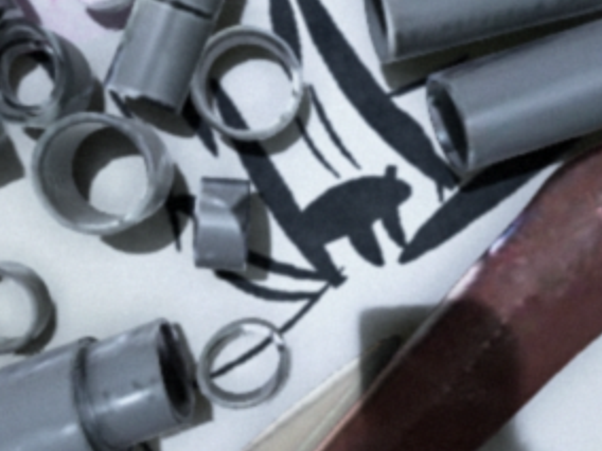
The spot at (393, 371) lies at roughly 14.8cm from the camera.
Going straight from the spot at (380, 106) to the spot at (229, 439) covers 10.1cm.
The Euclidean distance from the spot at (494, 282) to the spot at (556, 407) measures 4.7cm.
